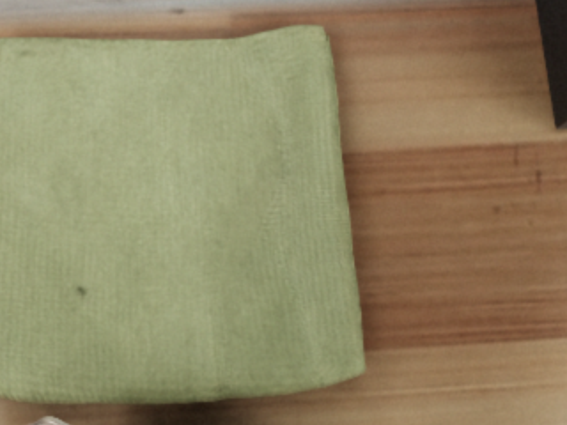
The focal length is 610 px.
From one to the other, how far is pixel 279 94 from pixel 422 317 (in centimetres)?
7.9

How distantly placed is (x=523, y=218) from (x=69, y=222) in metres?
0.136

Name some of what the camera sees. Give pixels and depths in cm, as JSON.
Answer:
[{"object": "green cloth", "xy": [130, 264], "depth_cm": 17.2}]

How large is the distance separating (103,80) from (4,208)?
4.7 cm

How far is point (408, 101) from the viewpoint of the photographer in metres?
0.193

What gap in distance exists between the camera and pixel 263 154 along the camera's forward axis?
0.179 m

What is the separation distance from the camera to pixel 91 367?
0.545 ft

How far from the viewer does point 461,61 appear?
197mm

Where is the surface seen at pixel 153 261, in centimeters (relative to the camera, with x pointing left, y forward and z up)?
(3.7, 17.3, -1.4)

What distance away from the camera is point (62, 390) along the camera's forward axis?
16.4 cm

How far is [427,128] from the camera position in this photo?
192 mm

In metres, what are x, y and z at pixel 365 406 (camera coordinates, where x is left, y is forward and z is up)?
(-0.024, 0.175, -0.056)

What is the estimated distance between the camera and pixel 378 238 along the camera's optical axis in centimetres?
18.5

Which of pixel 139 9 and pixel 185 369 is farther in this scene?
pixel 139 9

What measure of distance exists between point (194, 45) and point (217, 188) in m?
0.046

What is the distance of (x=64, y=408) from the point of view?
172 millimetres

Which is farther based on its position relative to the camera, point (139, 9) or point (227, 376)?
point (139, 9)
